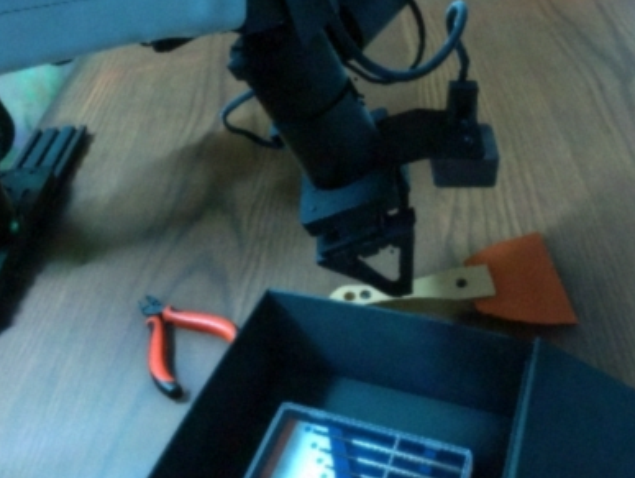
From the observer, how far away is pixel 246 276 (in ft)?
2.047

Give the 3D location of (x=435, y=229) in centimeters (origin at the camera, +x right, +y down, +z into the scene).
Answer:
(10.7, -1.0, 63.8)

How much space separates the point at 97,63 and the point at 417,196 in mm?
549

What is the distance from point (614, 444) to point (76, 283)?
458mm

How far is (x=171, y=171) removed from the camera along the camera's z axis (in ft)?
2.496

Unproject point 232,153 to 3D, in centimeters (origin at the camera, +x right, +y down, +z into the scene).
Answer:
(-9.2, -9.5, 77.3)

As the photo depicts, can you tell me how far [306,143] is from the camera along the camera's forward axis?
43.7cm

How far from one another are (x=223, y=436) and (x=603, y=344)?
0.910 feet

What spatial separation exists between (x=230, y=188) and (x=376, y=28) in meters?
0.321

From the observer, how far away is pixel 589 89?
2.564 feet

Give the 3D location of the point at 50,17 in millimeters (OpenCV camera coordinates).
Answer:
(-104, -87, 276)

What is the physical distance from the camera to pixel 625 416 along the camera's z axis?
41.2 centimetres

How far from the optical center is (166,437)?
0.514m

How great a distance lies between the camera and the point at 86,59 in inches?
39.37

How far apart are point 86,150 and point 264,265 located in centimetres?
31.0

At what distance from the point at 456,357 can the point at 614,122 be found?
1.309ft

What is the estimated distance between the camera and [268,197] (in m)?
0.705

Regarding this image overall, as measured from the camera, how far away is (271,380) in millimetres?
527
